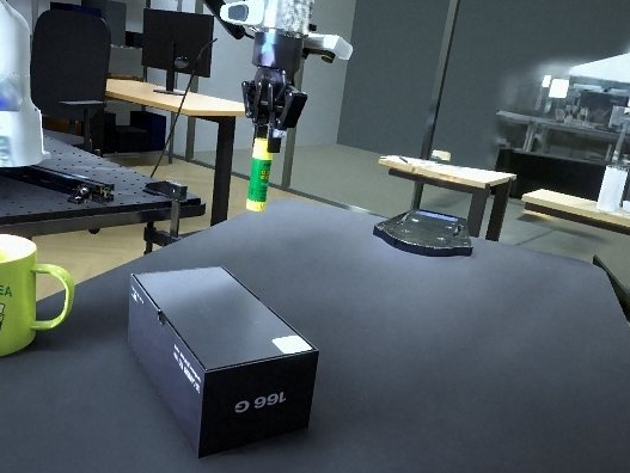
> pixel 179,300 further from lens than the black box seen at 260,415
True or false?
true
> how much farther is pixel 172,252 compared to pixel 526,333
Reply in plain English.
4.9in behind.
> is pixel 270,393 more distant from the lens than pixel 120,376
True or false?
false
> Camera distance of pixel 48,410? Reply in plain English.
18.9in or so.
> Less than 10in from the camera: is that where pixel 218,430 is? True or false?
false
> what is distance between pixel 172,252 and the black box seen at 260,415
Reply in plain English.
They're about 17.9in apart.
